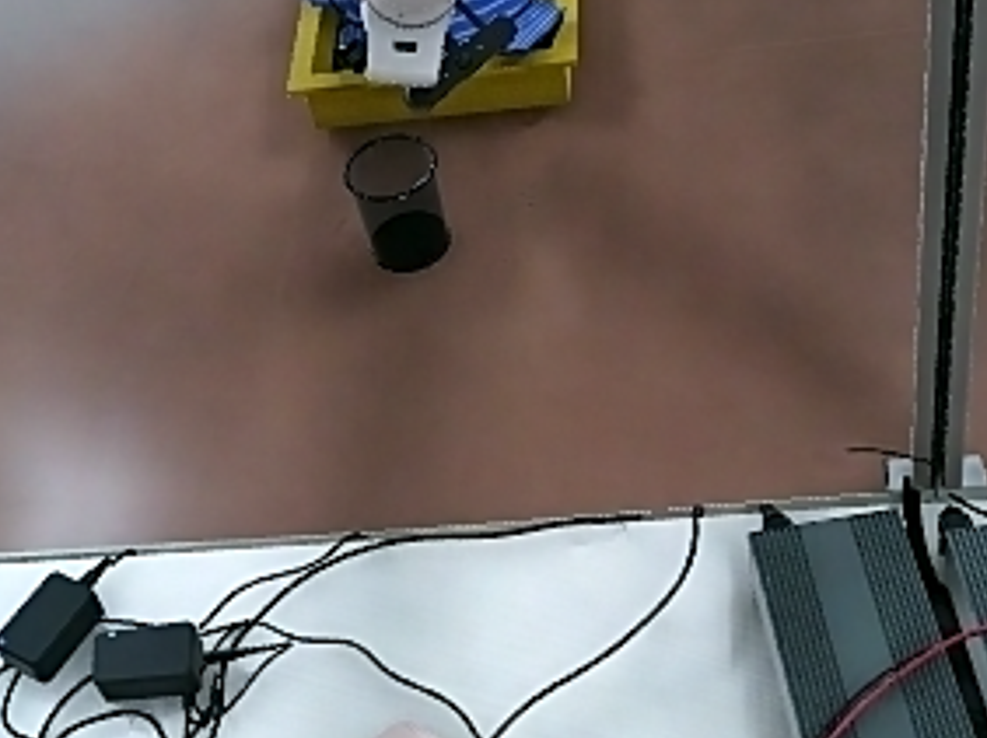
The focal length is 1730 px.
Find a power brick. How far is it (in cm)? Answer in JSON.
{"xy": [50, 610], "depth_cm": 144.1}
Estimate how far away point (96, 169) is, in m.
1.87
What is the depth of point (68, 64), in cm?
200.9
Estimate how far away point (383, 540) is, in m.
1.46
